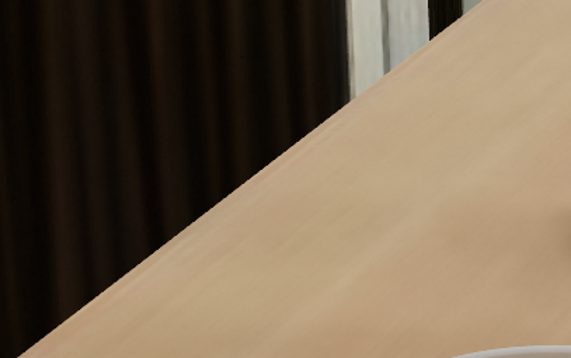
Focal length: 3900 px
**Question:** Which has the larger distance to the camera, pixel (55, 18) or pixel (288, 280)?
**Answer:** pixel (55, 18)

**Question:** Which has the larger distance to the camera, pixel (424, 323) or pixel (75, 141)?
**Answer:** pixel (75, 141)

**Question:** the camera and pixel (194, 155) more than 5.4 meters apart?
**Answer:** nope

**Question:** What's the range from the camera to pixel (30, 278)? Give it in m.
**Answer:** 2.16 meters

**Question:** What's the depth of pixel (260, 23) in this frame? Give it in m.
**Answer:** 2.24 meters

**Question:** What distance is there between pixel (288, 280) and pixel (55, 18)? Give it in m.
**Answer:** 0.74 meters

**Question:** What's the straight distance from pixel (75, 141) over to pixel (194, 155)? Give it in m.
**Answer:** 0.09 meters

